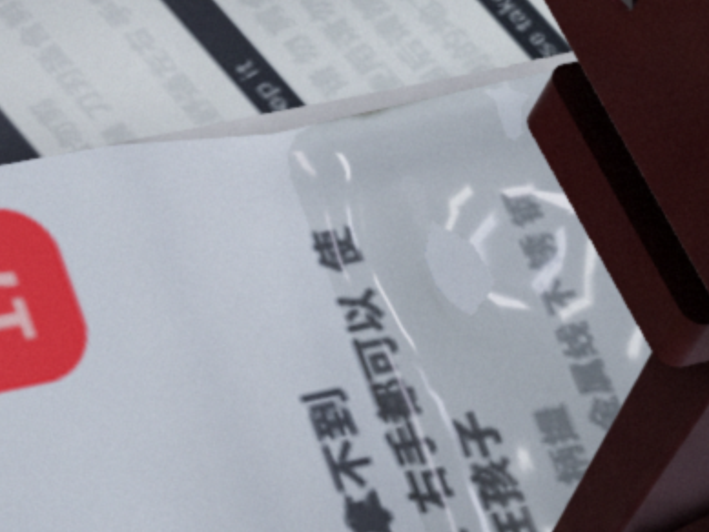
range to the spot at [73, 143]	49.4 cm.
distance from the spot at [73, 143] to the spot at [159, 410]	6.0 cm.
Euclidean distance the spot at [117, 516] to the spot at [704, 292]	8.9 cm.
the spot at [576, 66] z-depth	37.5 cm.
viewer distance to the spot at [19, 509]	43.2 cm.
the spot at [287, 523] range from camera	44.1 cm.
